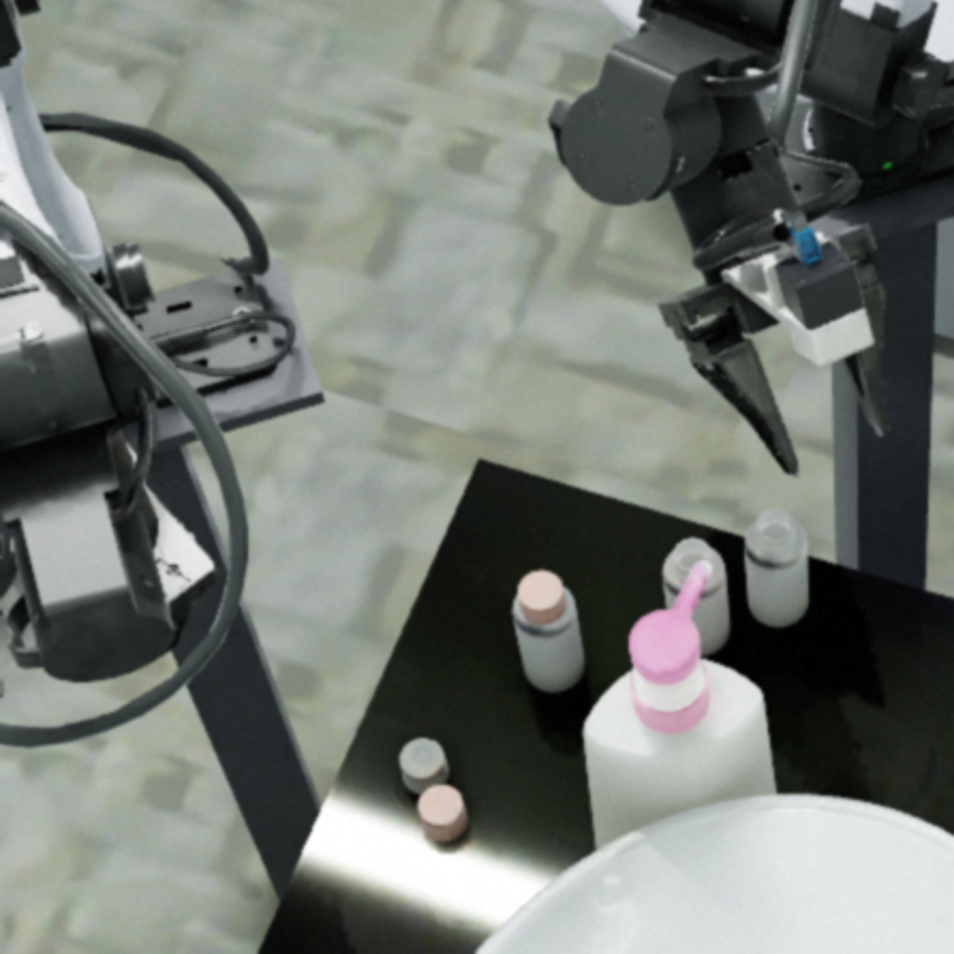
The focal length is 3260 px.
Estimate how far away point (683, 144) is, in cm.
150.4
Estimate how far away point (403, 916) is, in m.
1.67
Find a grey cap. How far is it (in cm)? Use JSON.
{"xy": [428, 771], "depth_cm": 168.4}
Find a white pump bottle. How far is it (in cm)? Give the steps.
Location: (706, 728)
Edge pixels: (584, 724), (744, 676)
Apparent size = √((744 − 584)² + (724 − 676)²) = 167 px
Actual size ≈ 7.8 cm
Distance = focal length × actual size ÷ apparent size = 3260 × 7.8 ÷ 167 = 152.3 cm
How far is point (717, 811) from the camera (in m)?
1.54
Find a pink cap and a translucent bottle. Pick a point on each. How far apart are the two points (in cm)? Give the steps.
Pink cap: pixel (537, 610), depth ≈ 164.8 cm
Translucent bottle: pixel (544, 659), depth ≈ 168.7 cm
Gap in the image plane ≈ 2.8 cm
Depth gap = 168.7 − 164.8 = 3.9 cm
Distance = √(gap in the image plane² + depth gap²) = √(2.8² + 3.9²) = 4.8 cm
